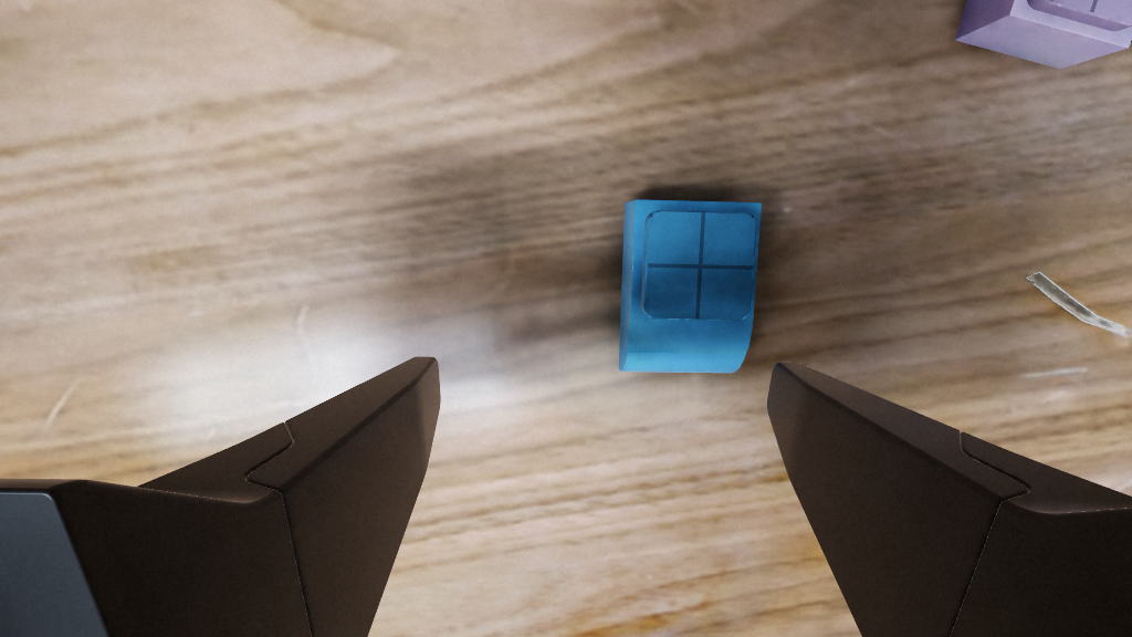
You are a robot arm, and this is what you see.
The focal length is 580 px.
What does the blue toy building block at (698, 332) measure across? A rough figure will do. 0.03 meters
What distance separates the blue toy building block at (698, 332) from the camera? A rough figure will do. 0.15 meters
